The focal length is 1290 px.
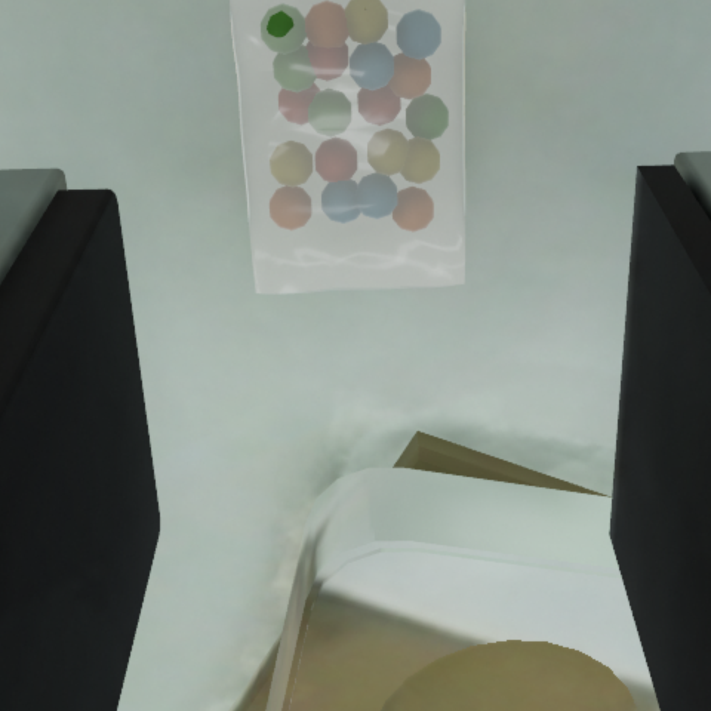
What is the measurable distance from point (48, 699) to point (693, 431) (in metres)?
0.03

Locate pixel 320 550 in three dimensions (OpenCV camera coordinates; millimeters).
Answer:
(-3, 18, 116)

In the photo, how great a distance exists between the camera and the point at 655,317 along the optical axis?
0.07m

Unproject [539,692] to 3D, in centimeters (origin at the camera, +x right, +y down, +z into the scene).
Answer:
(1.9, 3.4, 12.8)

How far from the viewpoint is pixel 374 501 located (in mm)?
118

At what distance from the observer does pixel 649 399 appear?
6.7 centimetres

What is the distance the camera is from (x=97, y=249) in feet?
0.22

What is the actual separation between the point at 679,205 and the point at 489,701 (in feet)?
0.25

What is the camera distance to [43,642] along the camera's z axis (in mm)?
53

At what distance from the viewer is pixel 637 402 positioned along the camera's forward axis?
7.0 cm

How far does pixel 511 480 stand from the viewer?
12.8 centimetres

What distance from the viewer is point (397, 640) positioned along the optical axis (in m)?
0.12

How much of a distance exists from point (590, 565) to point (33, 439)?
0.07m

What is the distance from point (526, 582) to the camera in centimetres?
11.4

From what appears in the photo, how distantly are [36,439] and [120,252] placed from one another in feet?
0.07

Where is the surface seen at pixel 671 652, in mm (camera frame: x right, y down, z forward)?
(16, 15, 63)
